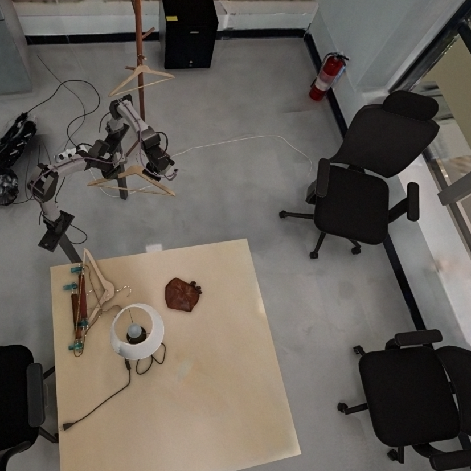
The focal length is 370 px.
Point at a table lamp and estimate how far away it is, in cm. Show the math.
Pixel: (125, 351)
Edges: (110, 331), (163, 331)
Span in pixels = 163 - 110 = 53 px
Physical span ≈ 21.3 cm
Depth = focal length × physical span / span in pixels = 370 × 21.3 / 53 = 148.7 cm
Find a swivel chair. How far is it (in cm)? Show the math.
Pixel: (384, 126)
Edges: (314, 259), (437, 103)
Span in pixels = √((437 - 314)² + (259 - 103)²) = 199 px
Physical span ≈ 122.7 cm
Depth = focal length × physical span / span in pixels = 370 × 122.7 / 199 = 228.1 cm
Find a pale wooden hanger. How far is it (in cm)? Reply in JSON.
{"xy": [130, 170], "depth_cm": 188.8}
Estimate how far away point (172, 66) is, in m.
3.200
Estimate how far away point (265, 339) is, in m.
1.751
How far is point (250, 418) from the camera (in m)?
1.615
